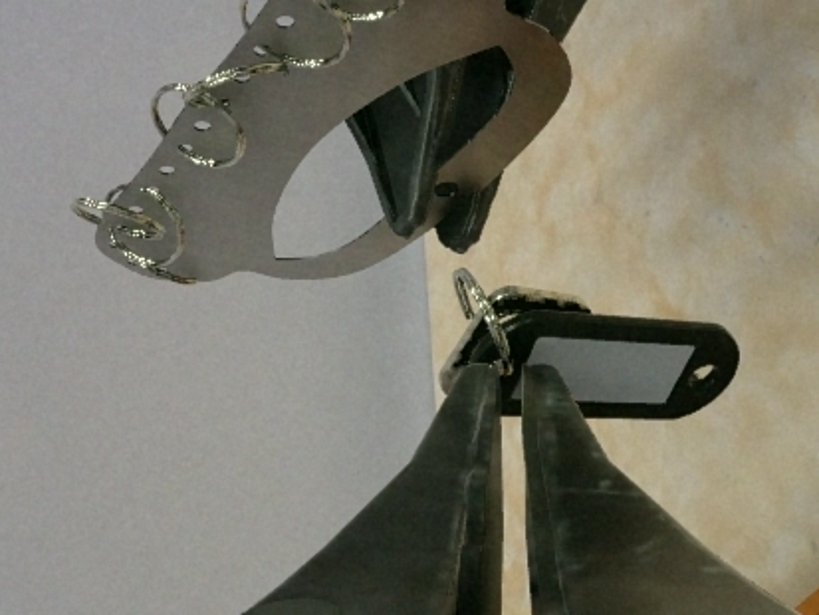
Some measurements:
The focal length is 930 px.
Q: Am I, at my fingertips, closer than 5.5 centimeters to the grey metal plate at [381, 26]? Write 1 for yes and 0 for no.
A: 0
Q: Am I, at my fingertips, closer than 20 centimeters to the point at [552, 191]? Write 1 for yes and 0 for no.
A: 0
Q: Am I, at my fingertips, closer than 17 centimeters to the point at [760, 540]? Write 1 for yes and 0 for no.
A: 0
